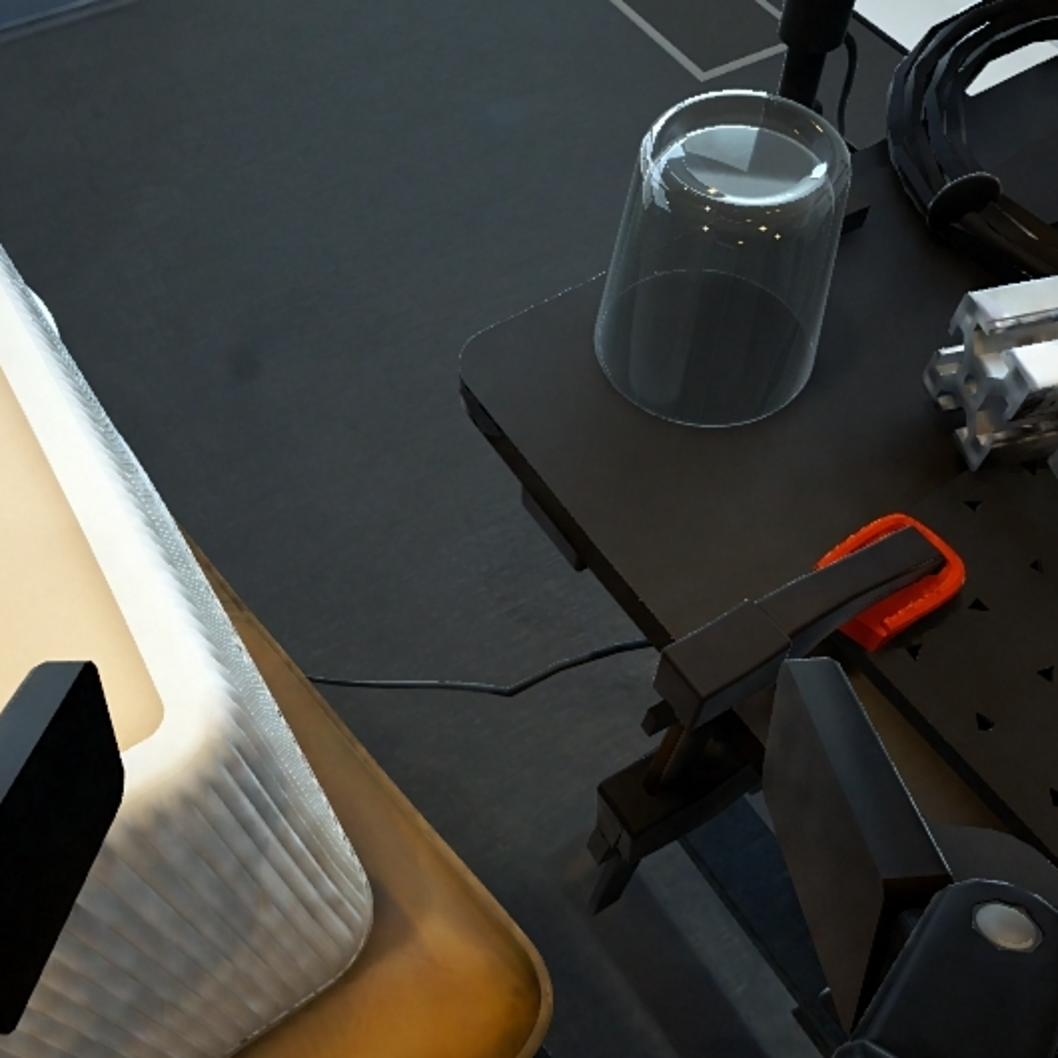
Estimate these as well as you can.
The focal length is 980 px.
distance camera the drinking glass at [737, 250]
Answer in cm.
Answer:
27.4 cm
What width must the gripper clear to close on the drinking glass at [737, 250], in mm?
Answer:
66 mm
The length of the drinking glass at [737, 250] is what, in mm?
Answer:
100 mm
